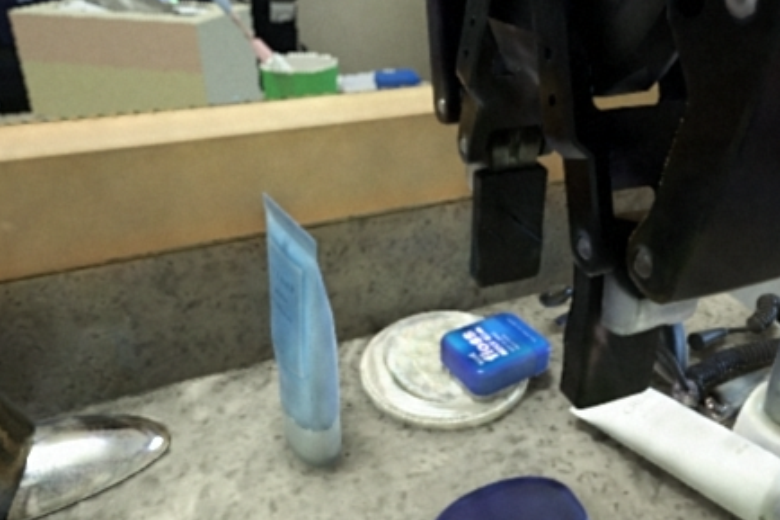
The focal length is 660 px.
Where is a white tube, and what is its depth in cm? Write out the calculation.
Location: (667, 436)
Opposite edges: (668, 473), (703, 417)
Size in the image = sqrt((703 - 668)^2 + (473 - 417)^2) = 66 px
Real size: about 3.0 cm
Distance = focal length * real size / size in the image = 660 * 3.0 / 66 = 30.0 cm
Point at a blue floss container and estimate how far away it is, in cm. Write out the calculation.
Location: (482, 344)
Opposite edges: (450, 372), (537, 332)
Size in the image = sqrt((537 - 450)^2 + (372 - 332)^2) = 96 px
Real size: about 5.3 cm
Distance = focal length * real size / size in the image = 660 * 5.3 / 96 = 36.4 cm
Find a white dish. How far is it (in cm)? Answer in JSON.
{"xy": [421, 384], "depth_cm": 34.4}
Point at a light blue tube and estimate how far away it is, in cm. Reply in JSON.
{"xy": [311, 321], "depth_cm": 26.7}
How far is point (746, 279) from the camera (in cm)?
11.4
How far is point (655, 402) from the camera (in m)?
0.32
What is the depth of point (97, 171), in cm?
29.6
